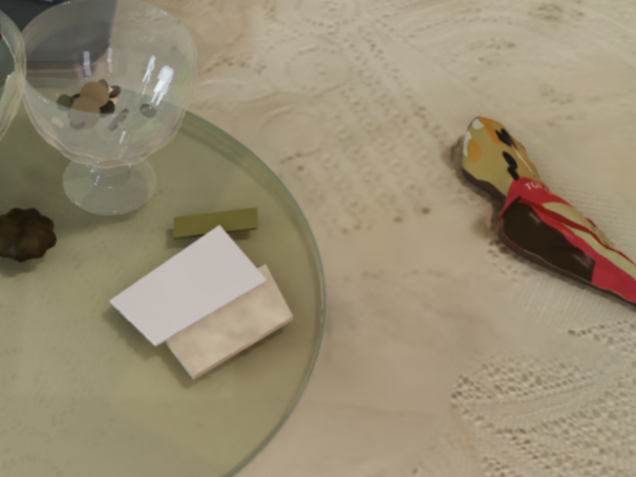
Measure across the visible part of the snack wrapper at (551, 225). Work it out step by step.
Actual size ≈ 4.2 cm
Edges: (520, 255), (572, 206)
Apparent size = √((572 − 520)² + (255 − 206)²) = 71 px
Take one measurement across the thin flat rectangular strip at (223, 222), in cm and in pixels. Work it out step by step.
Actual size ≈ 4.8 cm
Edges: (174, 228), (257, 218)
Apparent size = √((257 − 174)² + (228 − 218)²) = 84 px
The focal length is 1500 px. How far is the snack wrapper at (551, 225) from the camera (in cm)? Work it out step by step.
Distance from the camera = focal length × actual size ÷ apparent size = 1500 × 4.2 ÷ 71 = 88.7 cm
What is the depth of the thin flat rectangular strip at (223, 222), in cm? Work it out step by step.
Distance from the camera = focal length × actual size ÷ apparent size = 1500 × 4.8 ÷ 84 = 85.7 cm
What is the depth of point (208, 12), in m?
0.996
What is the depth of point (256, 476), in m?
0.764
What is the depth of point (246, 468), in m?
0.767
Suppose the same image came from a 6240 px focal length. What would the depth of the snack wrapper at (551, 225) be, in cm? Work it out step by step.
Distance from the camera = focal length × actual size ÷ apparent size = 6240 × 4.2 ÷ 71 = 369.1 cm
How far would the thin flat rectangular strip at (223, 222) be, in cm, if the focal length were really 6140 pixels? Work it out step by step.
Distance from the camera = focal length × actual size ÷ apparent size = 6140 × 4.8 ÷ 84 = 350.9 cm
